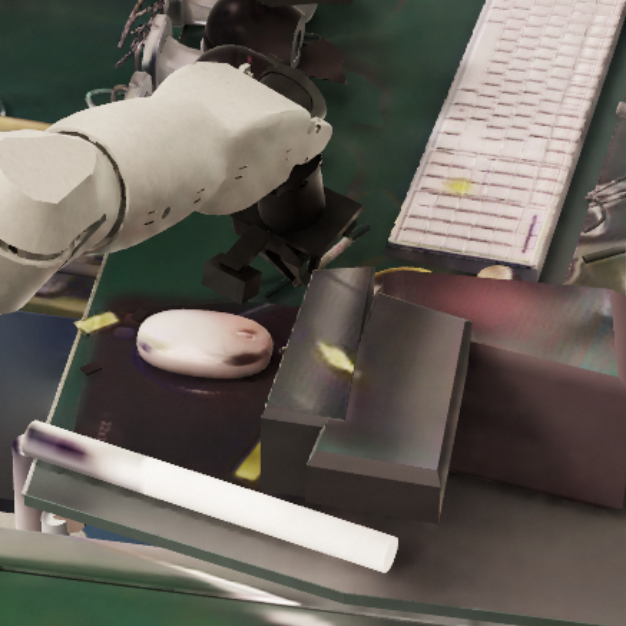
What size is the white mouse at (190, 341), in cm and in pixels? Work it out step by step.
Physical size ~ 11.6 cm
Endpoints: (137, 335), (271, 352)
Apparent size = sqrt((271 - 137)**2 + (352 - 335)**2) = 135 px
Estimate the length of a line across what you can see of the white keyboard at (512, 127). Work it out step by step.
Physical size ~ 14.6 cm
Endpoints: (442, 104), (581, 150)
Apparent size = sqrt((581 - 442)**2 + (150 - 104)**2) = 146 px
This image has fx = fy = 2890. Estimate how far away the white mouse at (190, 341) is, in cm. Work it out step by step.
Distance from the camera = focal length * physical size / apparent size = 2890 * 11.6 / 135 = 248.3 cm
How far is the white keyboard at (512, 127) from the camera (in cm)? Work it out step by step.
Distance from the camera = focal length * physical size / apparent size = 2890 * 14.6 / 146 = 289.0 cm
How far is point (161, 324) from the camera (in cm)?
249.6
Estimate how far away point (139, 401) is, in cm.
246.3
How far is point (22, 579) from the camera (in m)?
2.330
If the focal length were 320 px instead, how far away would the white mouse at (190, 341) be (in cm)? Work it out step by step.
Distance from the camera = focal length * physical size / apparent size = 320 * 11.6 / 135 = 27.5 cm
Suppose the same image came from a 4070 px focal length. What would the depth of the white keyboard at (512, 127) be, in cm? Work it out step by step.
Distance from the camera = focal length * physical size / apparent size = 4070 * 14.6 / 146 = 407.0 cm
